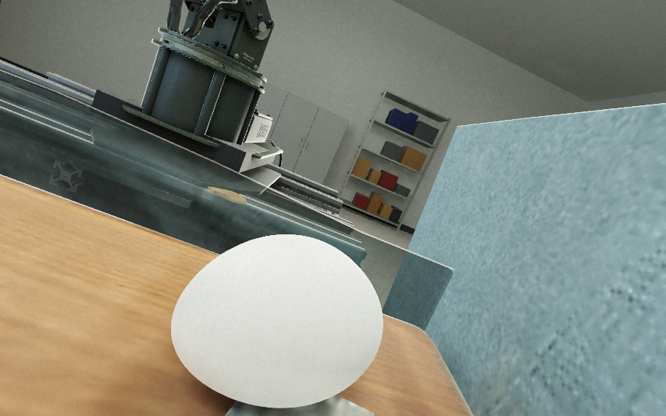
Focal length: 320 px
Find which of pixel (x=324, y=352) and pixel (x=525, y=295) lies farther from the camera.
Pixel (x=525, y=295) is further.
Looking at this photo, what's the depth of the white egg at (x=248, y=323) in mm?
The depth is 64 mm.
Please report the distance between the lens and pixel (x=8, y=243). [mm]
I'd estimate 102 mm.
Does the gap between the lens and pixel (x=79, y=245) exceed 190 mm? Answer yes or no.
No
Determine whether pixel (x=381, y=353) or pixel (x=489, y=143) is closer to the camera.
That would be pixel (x=381, y=353).
